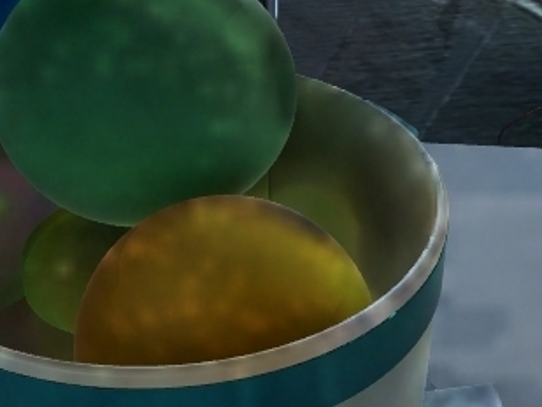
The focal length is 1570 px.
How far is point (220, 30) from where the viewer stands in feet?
1.075

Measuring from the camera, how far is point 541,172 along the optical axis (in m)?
0.507

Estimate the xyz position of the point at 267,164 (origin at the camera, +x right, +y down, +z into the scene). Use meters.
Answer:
(-0.001, -0.009, 0.343)

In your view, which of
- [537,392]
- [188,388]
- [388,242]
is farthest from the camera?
[537,392]

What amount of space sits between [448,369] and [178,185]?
12.3 cm

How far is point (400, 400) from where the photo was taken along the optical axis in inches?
12.88

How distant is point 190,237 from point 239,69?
0.127ft

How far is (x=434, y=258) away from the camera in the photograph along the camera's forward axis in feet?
1.041

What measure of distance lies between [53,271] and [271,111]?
71mm

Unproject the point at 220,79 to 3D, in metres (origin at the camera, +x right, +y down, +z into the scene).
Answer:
(-0.010, -0.025, 0.325)

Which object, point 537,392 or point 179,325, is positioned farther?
point 537,392

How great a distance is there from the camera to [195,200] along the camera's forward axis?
12.88 inches

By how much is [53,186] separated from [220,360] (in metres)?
0.072

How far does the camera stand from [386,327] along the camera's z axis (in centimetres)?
30.5

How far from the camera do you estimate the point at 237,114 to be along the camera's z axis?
1.075 ft

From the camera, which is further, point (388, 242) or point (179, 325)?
point (388, 242)

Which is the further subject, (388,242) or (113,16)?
(388,242)

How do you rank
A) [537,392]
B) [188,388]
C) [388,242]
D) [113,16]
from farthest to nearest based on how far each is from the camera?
1. [537,392]
2. [388,242]
3. [113,16]
4. [188,388]

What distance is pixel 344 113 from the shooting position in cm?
37.4

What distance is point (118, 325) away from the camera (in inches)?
12.19

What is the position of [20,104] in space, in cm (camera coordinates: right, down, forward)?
(-5.3, -2.1, 33.4)

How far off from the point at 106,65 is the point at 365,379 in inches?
3.27

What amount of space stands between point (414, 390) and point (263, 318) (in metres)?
0.048
